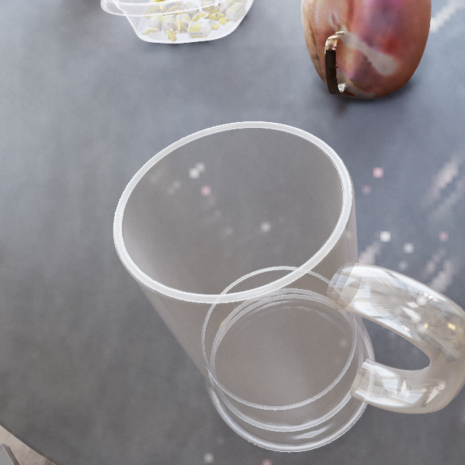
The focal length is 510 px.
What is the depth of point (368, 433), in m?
0.27
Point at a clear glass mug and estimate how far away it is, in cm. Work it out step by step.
Position in the image: (253, 214)
Edge pixels: (165, 147), (379, 408)
Apparent span = √((379 - 165)² + (408 - 147)²) = 338 px
Actual span ≈ 15.4 cm
Distance = focal length × actual span / apparent span = 510 × 15.4 / 338 = 23.2 cm
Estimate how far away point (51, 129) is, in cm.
50.2
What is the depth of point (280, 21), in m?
0.54
